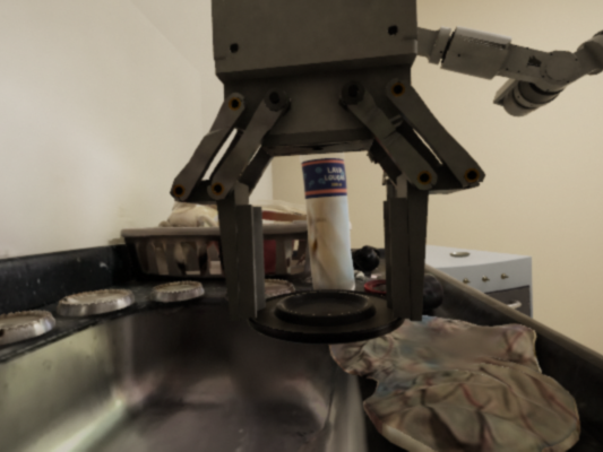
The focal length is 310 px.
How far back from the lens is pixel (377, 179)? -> The depth of pixel (377, 179) is 185.9 cm.
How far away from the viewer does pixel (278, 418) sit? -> From where the picture was taken, pixel (278, 418) is about 35.6 cm away.
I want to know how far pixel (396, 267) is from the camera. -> The distance between the camera and pixel (396, 267) comes out to 14.0 cm.
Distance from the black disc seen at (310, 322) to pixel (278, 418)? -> The segment joining pixel (278, 418) and the black disc seen at (310, 322) has a length of 28.5 cm.
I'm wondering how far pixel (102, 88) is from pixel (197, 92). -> The segment joining pixel (197, 92) and pixel (102, 88) has a length of 41.0 cm.
